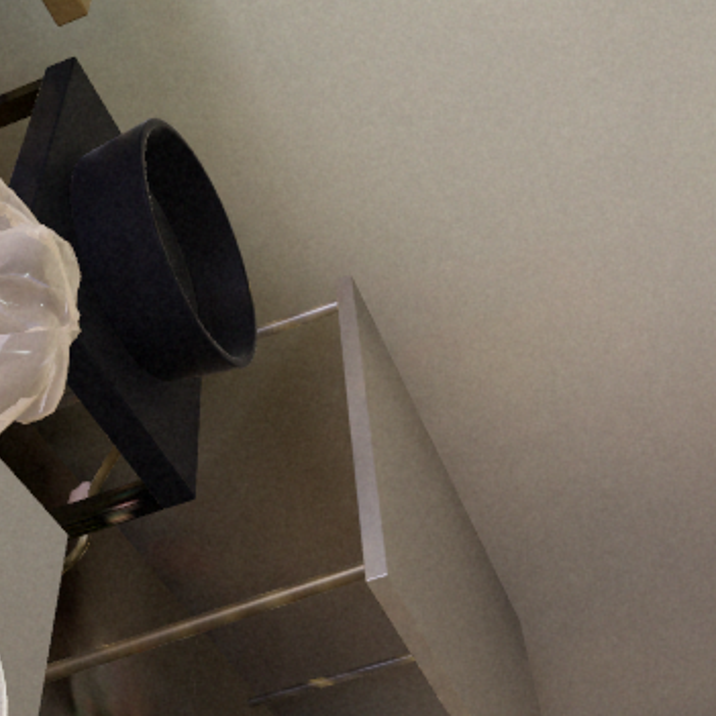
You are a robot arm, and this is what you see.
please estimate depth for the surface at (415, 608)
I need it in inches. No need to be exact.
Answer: 65 in
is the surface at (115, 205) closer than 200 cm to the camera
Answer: yes
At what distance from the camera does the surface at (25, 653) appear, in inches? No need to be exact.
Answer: 24 in
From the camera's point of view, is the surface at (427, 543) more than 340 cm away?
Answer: no
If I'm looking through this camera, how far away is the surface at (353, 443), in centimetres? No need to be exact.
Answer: 176 cm
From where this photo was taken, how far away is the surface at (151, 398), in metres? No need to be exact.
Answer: 1.43 m
